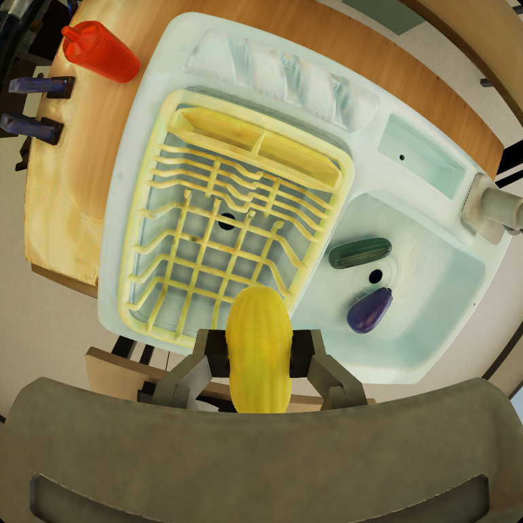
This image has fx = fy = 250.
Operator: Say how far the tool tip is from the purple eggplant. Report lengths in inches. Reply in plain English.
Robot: roughly 6.9 inches
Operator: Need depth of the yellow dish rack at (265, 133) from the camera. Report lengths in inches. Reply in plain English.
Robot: About 5.3 inches from the camera.
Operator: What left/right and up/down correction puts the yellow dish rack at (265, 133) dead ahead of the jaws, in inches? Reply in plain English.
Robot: 0.1 inches to the right and 3.5 inches up.
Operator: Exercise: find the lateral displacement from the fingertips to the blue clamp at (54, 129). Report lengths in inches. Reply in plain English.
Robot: That's 8.3 inches to the left.
